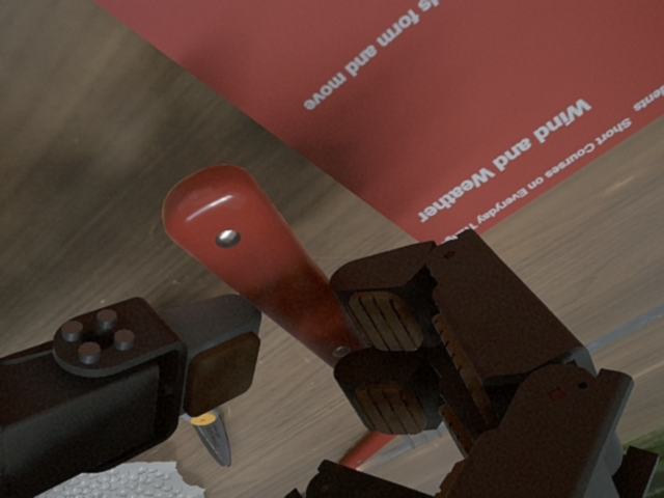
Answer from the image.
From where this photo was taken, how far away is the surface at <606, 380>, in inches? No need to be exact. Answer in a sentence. From where the picture was taken, the surface at <606, 380> is about 3 inches away.
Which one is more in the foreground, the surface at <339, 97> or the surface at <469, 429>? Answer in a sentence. Of the two, the surface at <339, 97> and the surface at <469, 429>, the one nearest the camera is the surface at <469, 429>.
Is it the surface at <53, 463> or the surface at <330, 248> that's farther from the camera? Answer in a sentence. Between the surface at <330, 248> and the surface at <53, 463>, the one that lies farther from the camera is the surface at <330, 248>.
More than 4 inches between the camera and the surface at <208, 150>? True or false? True
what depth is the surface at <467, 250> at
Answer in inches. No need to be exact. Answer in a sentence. Looking through the camera, the surface at <467, 250> is about 5 inches away.
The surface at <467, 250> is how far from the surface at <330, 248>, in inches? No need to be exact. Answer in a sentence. The straight-line distance between the surface at <330, 248> and the surface at <467, 250> is 6 inches.
